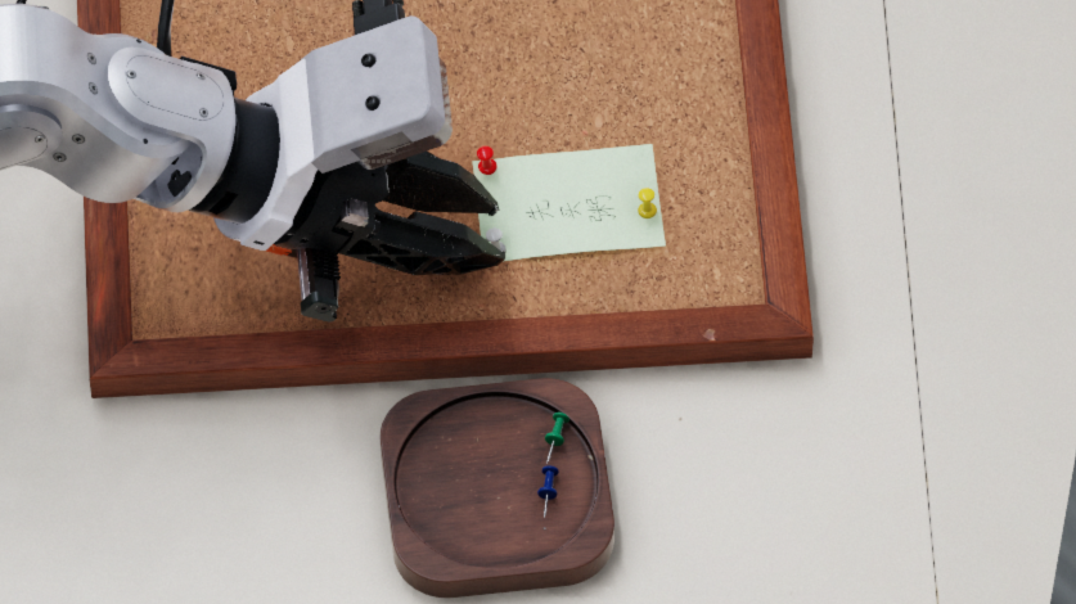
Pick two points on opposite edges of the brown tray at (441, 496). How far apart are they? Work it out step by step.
Actual size: about 9.1 cm
Opposite edges: (385, 499), (608, 476)
Apparent size = sqrt((608 - 385)^2 + (499 - 476)^2) = 224 px
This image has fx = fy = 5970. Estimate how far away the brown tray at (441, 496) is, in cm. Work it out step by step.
Distance = focal length * actual size / apparent size = 5970 * 9.1 / 224 = 242.5 cm
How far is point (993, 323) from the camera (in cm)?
247.9
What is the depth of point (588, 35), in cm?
253.5
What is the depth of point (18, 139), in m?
2.325
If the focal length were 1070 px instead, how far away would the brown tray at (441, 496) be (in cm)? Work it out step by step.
Distance = focal length * actual size / apparent size = 1070 * 9.1 / 224 = 43.5 cm
